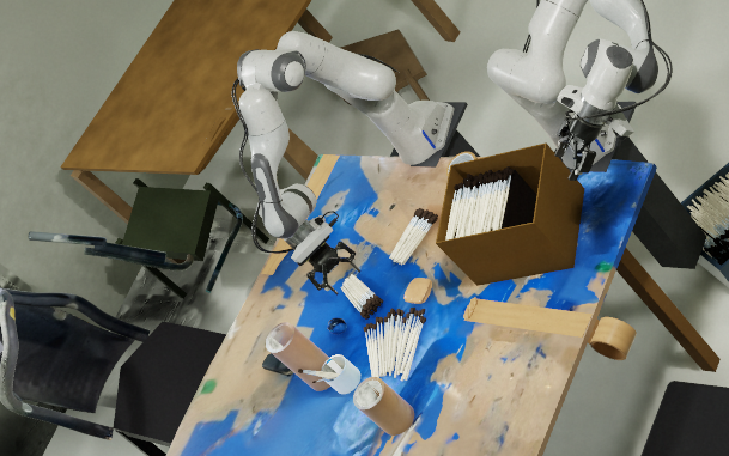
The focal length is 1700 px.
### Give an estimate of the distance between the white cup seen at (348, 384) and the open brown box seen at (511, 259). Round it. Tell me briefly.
They're about 2 ft apart.

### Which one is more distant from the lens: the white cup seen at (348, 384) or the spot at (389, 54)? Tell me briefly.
The spot at (389, 54), I'd say.

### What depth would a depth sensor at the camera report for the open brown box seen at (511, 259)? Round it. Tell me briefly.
Somewhere near 15 ft.

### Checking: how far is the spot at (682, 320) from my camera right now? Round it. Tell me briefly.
The depth is 16 ft.

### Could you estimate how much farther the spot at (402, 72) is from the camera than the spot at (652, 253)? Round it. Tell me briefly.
Close to 5 ft.

